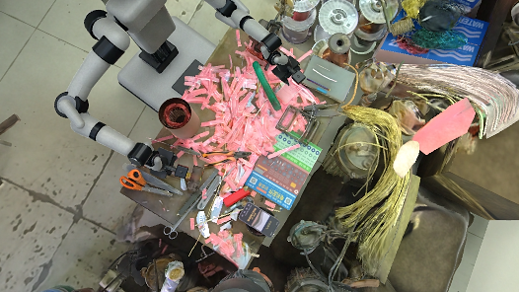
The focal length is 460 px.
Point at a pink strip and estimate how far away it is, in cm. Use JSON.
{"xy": [210, 83], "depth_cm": 199.6}
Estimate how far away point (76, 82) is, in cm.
152.8
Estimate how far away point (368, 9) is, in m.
2.348
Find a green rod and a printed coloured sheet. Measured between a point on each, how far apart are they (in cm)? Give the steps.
Green rod: pixel (269, 94), depth ~ 197.8 cm
Printed coloured sheet: pixel (275, 182), depth ~ 190.4 cm
Offset in the image plane ~ 36.2 cm
Depth offset = 197.8 - 190.4 = 7.4 cm
Distance = sqrt(offset in the image plane**2 + depth offset**2) = sqrt(36.2**2 + 7.4**2) = 36.9 cm
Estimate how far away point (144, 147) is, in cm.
153.6
